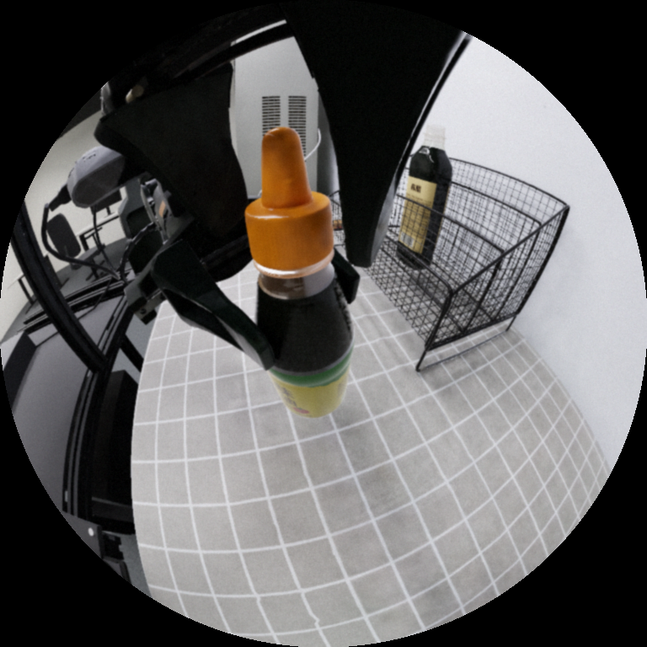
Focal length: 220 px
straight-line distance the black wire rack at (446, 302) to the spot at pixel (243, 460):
0.233 metres
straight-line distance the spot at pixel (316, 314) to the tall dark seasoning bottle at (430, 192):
0.287 metres
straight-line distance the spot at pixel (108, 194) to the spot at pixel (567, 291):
0.499 metres
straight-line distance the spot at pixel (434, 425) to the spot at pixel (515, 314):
0.236 metres
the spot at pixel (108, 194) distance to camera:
0.060 metres
